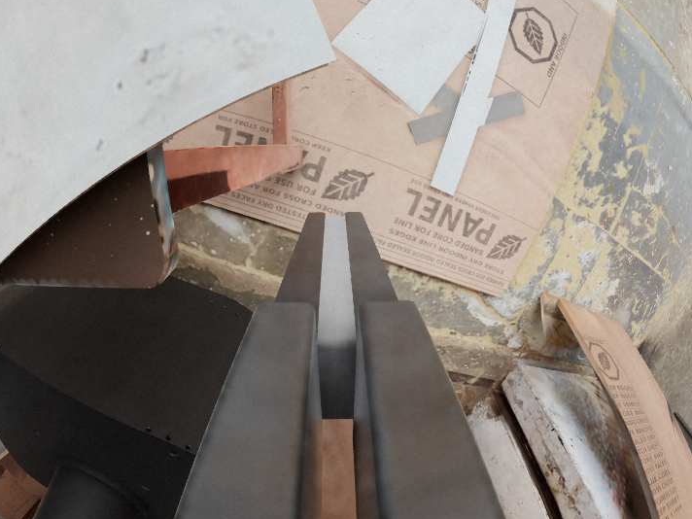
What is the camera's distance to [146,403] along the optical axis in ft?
0.94

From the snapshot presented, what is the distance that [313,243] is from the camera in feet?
0.22

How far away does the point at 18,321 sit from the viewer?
262mm

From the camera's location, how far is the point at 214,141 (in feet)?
1.71

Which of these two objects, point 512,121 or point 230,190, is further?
point 512,121

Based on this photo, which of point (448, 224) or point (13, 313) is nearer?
point (13, 313)

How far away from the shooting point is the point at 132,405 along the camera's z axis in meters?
0.28

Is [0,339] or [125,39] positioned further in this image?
[0,339]

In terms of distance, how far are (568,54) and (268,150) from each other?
61.5 cm

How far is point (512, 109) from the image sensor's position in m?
0.51

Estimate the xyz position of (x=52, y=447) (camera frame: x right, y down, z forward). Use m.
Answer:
(-0.447, 0.291, 0.300)

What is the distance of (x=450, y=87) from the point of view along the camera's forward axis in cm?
50.0

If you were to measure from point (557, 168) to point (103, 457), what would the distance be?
920mm

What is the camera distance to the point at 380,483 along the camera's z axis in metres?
0.02

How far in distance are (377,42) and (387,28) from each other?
1.22 inches

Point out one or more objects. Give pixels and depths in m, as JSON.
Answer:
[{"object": "white square sheet", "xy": [421, 49], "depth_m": 0.468}, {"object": "long white strip", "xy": [495, 27], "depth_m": 0.445}, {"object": "grey strip", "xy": [438, 126], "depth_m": 0.528}, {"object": "light brown panel", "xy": [661, 433], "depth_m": 0.417}, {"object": "brown wooden stool", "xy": [128, 249], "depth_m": 0.102}]

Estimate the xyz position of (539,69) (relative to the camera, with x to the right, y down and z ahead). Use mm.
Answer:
(374, -362, 481)

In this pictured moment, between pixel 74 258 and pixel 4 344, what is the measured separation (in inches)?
13.00
